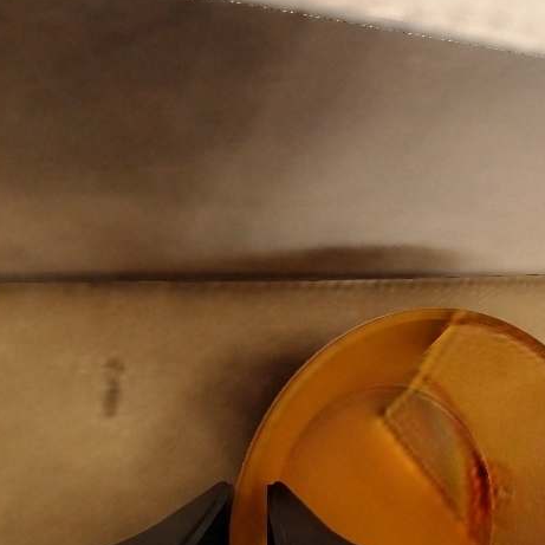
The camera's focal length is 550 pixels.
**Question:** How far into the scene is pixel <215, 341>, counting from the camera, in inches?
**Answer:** I'd say 5.2in.

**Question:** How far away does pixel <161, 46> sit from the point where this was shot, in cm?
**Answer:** 4.4cm, roughly.

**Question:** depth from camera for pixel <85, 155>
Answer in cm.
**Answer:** The depth is 6.3cm.

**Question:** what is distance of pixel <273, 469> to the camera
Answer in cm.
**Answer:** Somewhere near 9.9cm.

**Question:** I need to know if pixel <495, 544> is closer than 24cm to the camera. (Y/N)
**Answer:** Y

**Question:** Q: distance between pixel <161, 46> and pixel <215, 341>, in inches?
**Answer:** Best guess: 3.8in.

